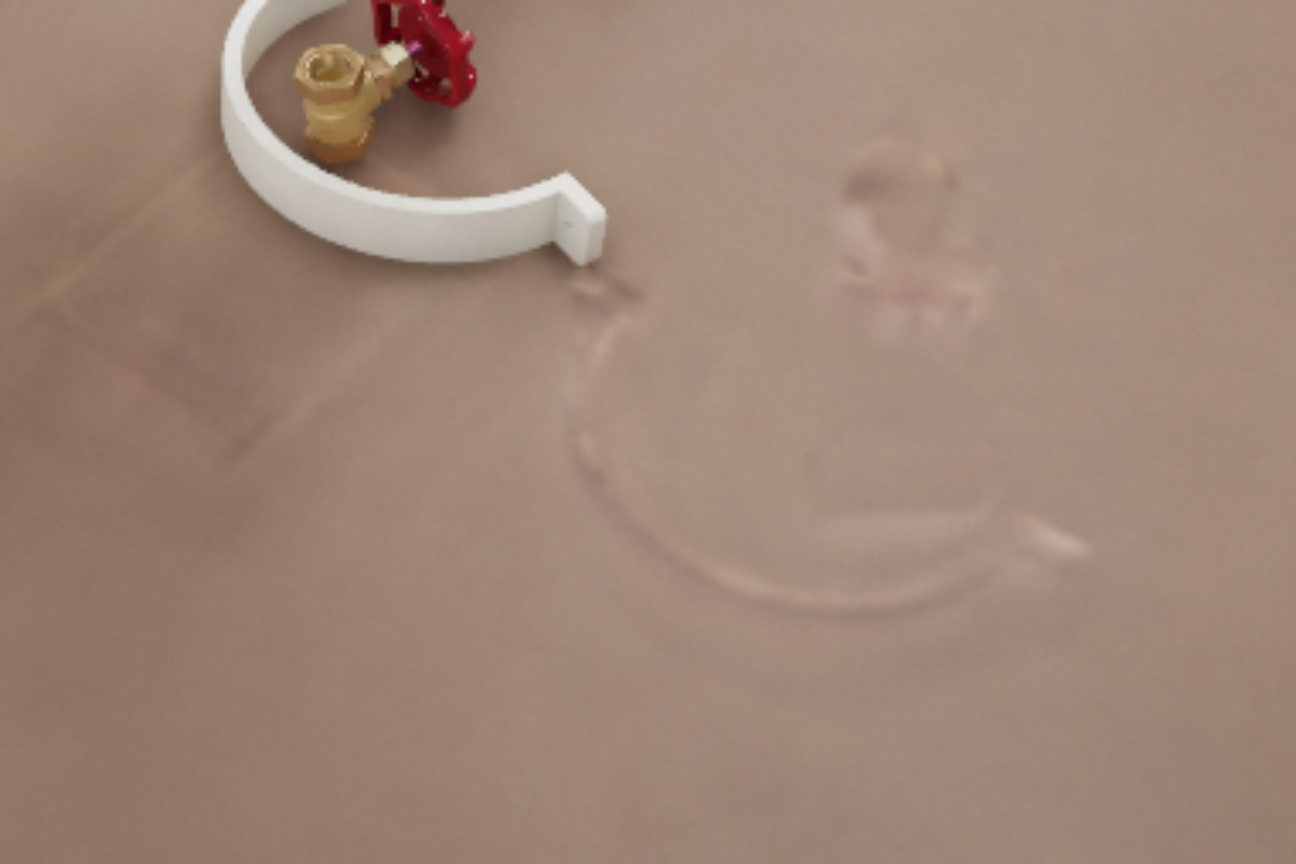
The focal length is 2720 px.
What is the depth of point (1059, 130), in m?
1.077
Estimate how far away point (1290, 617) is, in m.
0.903
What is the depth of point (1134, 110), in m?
1.088
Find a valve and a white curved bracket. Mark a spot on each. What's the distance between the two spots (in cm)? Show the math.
Valve: at (324, 73), depth ~ 103.6 cm
White curved bracket: at (324, 209), depth ~ 100.4 cm
Gap in the image plane ~ 5.0 cm
Depth gap = 103.6 - 100.4 = 3.2 cm
Total distance = sqrt(gap in the image plane**2 + depth gap**2) = sqrt(5.0**2 + 3.2**2) = 5.9 cm
